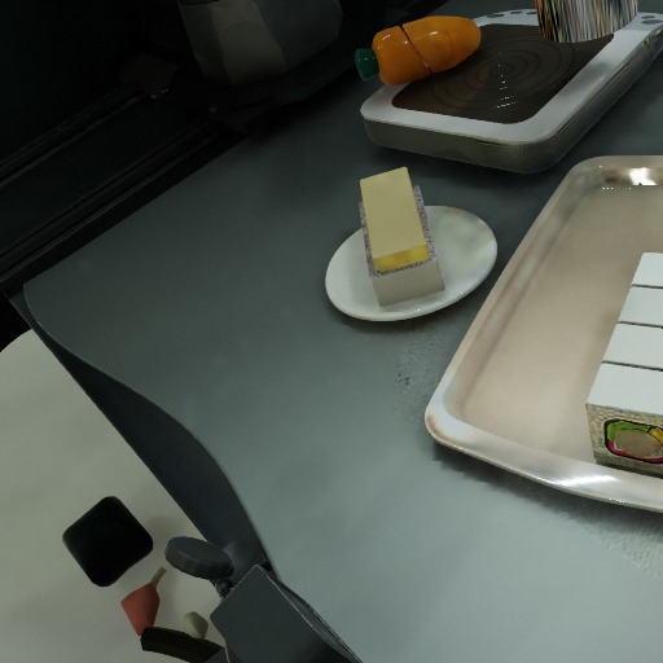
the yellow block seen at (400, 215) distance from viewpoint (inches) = 16.9
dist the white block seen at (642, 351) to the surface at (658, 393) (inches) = 0.9
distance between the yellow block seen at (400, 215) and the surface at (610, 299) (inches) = 4.6
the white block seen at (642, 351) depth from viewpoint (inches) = 12.2
